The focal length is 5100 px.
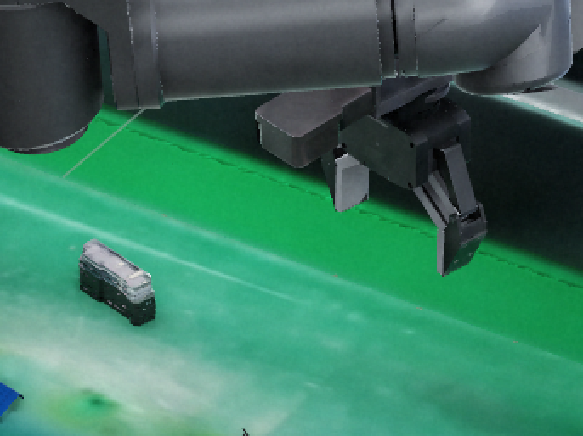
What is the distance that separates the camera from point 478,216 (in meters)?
3.577

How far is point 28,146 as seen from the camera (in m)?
3.170

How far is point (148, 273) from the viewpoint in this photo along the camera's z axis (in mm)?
3796

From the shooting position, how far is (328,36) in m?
3.124

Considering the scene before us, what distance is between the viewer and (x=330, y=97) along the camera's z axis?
350.5 cm

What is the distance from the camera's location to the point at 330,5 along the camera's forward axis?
3123 millimetres

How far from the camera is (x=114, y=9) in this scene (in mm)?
3099

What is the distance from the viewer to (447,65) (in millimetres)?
3146

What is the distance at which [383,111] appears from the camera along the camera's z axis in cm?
352.8
